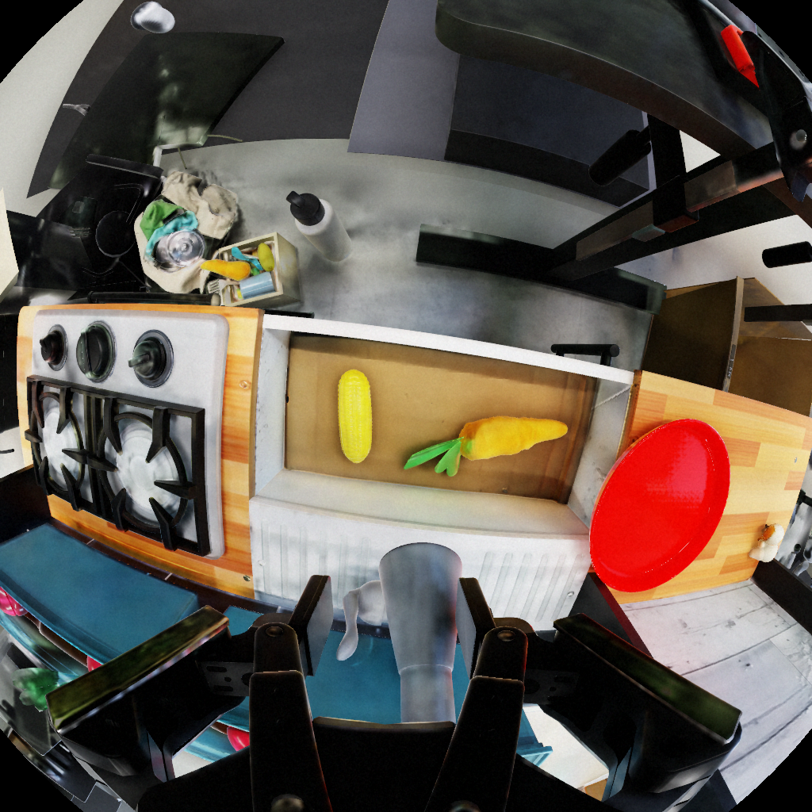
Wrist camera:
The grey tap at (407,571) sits 12 mm from the gripper's fingertips.
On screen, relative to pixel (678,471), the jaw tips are lower.
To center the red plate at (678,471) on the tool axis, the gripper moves 270 mm right and 9 mm up.
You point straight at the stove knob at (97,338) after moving 274 mm left and 134 mm up.
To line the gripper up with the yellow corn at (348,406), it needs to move 49 mm left.
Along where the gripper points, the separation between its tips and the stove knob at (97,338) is 109 mm.
